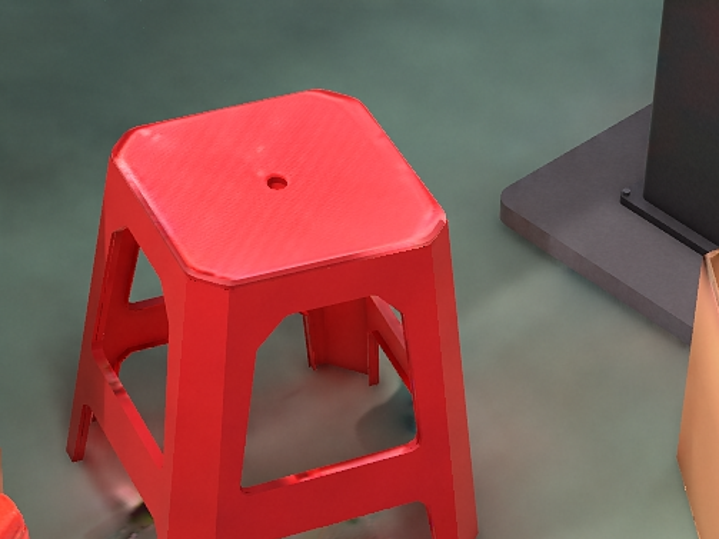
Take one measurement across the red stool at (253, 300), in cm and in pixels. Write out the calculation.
True size ≈ 47.5 cm
Opposite edges: (234, 105), (277, 538)
Size in pixels = √((277 - 234)² + (538 - 105)²) = 435 px
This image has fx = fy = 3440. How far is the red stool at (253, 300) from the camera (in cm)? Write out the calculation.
Distance = focal length × true size / size in pixels = 3440 × 47.5 / 435 = 375.6 cm
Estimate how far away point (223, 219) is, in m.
3.625
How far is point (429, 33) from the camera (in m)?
4.681
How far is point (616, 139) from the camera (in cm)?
445.9
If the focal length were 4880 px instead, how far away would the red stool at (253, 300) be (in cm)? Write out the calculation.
Distance = focal length × true size / size in pixels = 4880 × 47.5 / 435 = 532.9 cm
